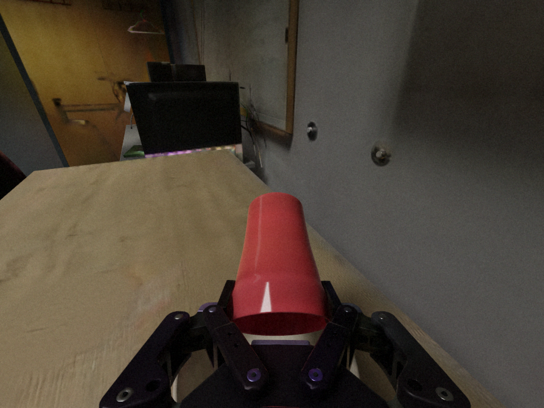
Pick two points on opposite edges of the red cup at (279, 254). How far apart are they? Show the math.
Actual span ≈ 12.3 cm
Opposite edges: (279, 192), (279, 335)
Span in the image = 335 - 192 = 143 px
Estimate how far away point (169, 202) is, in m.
0.580
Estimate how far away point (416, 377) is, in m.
0.097
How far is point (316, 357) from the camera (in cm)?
10.2
